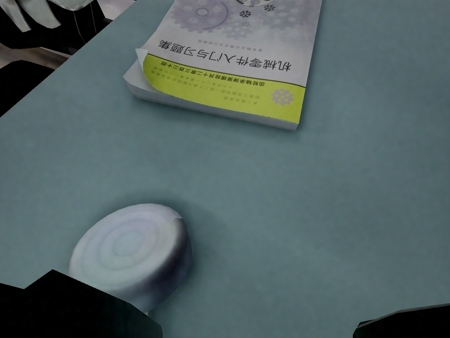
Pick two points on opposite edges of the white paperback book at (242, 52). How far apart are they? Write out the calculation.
Actual size ≈ 18.6 cm
Opposite edges: (151, 35), (309, 65)
Size in pixels = √((309 − 151)² + (65 − 35)²) = 161 px
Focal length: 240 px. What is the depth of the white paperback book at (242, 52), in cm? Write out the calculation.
Depth = focal length × actual size / size in pixels = 240 × 18.6 / 161 = 27.7 cm
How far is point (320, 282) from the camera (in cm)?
17.9
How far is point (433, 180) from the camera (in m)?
0.21
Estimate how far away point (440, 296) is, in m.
0.17
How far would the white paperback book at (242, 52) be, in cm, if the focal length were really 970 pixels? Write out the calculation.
Depth = focal length × actual size / size in pixels = 970 × 18.6 / 161 = 112.1 cm
